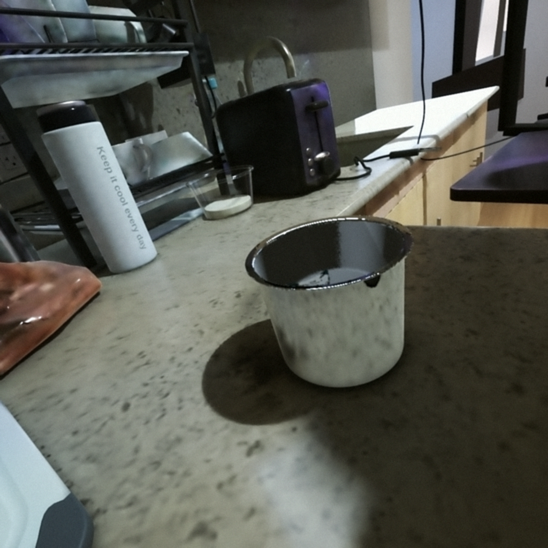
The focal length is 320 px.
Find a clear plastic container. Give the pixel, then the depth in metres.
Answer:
[230,196], 0.585 metres

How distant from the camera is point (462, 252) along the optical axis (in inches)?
12.27

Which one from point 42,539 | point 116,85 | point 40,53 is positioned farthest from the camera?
point 116,85

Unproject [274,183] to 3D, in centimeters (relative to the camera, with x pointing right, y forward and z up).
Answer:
(0.1, 64.5, 18.2)

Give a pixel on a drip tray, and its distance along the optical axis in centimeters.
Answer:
[52, 81], 49.2 centimeters

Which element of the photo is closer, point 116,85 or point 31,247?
point 31,247

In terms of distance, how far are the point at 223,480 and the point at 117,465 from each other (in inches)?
2.76

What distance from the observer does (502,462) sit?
0.146 metres

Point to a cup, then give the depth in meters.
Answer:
(345, 304), 0.168 meters

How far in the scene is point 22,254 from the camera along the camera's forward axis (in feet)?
1.368

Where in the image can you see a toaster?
(270, 142)

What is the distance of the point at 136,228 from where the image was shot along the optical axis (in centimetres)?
46.4

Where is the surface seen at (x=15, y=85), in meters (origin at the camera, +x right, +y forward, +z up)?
(-0.373, 0.466, 0.272)

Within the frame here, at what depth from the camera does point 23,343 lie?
0.308m

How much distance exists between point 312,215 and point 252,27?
1.022 m

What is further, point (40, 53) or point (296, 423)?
point (40, 53)

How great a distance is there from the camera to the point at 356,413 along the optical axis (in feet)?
0.605

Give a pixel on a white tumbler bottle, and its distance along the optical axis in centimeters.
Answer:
(106, 193), 42.6 centimeters

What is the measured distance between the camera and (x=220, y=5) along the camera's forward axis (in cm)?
103.0

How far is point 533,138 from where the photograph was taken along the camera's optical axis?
2.151 ft

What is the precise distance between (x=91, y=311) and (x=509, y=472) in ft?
1.327

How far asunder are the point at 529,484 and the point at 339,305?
10.9cm

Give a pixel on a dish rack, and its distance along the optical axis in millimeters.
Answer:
[189,44], 620 millimeters
